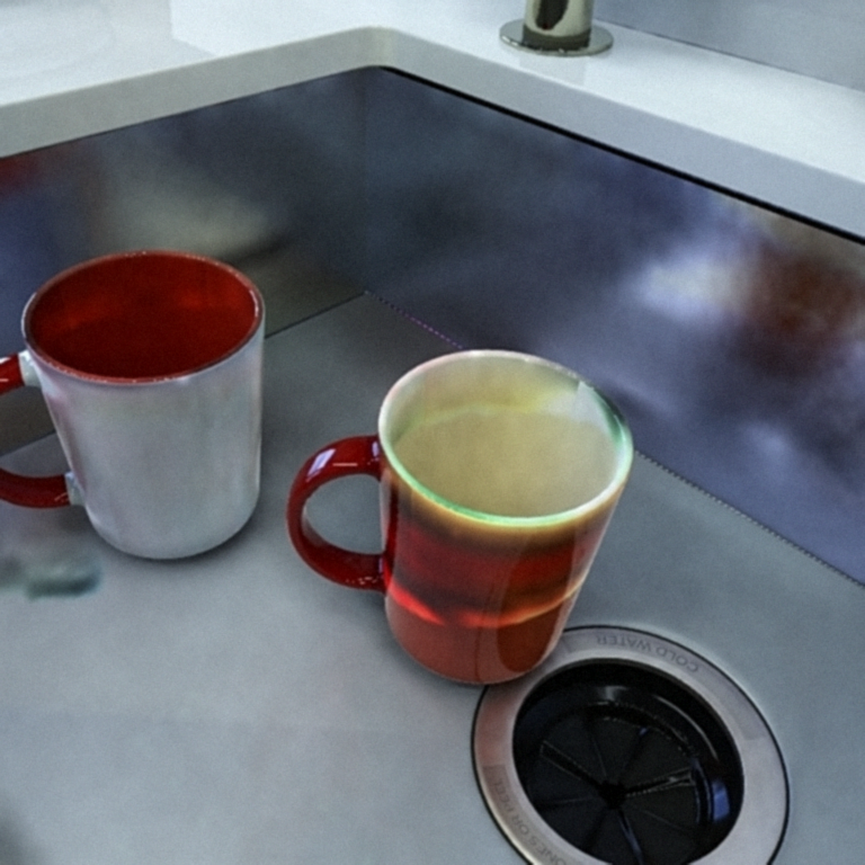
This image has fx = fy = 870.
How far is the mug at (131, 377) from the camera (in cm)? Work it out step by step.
True size ≈ 12.5 cm
Endpoints: (127, 552), (134, 251)
Apparent size = √((134 − 127)² + (552 − 251)²) = 301 px
Distance from the camera = focal length × true size / apparent size = 870 × 12.5 / 301 = 36.1 cm
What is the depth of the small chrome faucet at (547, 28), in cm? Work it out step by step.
True size ≈ 5.3 cm
Endpoints: (500, 28), (604, 28)
Apparent size = 604 − 500 = 104 px
Distance from the camera = focal length × true size / apparent size = 870 × 5.3 / 104 = 44.3 cm
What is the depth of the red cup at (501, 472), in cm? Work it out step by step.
True size ≈ 11.6 cm
Endpoints: (385, 605), (585, 378)
Apparent size = √((585 − 385)² + (605 − 378)²) = 303 px
Distance from the camera = focal length × true size / apparent size = 870 × 11.6 / 303 = 33.3 cm
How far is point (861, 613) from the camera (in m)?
0.364
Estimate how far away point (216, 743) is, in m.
0.314
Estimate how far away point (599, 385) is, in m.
0.433
